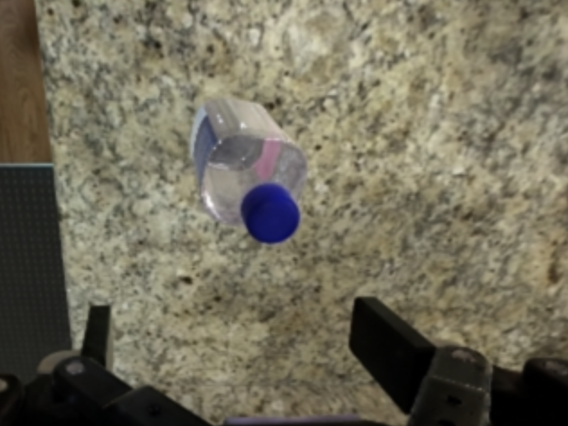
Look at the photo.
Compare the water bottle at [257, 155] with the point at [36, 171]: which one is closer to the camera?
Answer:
the water bottle at [257, 155]
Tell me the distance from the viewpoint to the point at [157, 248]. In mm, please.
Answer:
441 mm
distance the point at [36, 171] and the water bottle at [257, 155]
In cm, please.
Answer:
113.8 cm
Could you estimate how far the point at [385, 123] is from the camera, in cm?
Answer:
44.8 cm
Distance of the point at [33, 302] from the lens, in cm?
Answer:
134.4 cm
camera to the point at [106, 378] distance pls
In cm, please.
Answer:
9.7 cm
